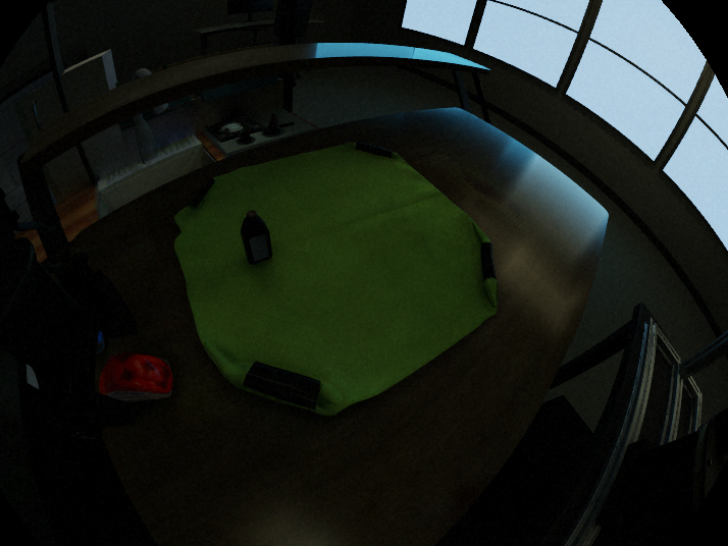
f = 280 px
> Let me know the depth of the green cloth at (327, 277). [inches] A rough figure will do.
9
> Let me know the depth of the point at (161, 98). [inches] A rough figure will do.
7
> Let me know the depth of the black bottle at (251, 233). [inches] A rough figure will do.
8
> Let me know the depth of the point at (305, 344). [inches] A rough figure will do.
7
